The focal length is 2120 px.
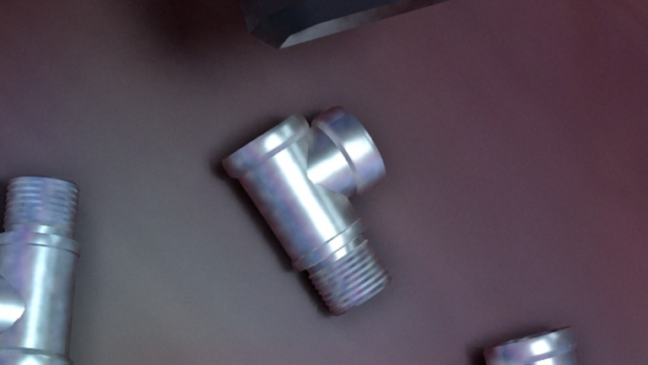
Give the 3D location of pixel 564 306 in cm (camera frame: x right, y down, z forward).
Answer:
(6.9, 3.5, 60.6)

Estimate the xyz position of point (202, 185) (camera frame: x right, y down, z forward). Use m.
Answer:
(-0.034, 0.001, 0.589)

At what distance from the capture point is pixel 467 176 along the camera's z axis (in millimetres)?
606

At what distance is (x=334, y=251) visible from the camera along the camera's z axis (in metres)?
0.571

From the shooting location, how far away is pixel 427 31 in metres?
0.610

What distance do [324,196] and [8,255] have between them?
0.086 m

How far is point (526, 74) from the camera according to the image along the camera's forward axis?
0.614 metres

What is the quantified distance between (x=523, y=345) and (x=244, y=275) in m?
0.080

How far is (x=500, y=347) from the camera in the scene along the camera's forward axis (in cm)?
57.8

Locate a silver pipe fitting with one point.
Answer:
(311, 166)

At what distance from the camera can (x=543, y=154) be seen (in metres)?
0.612

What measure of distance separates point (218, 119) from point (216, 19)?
0.029 metres

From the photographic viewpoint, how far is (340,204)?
575mm

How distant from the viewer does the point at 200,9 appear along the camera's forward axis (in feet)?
1.960

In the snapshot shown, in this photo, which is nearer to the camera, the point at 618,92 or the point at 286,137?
the point at 286,137

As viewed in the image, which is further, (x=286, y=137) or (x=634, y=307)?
(x=634, y=307)

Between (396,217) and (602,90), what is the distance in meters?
0.074
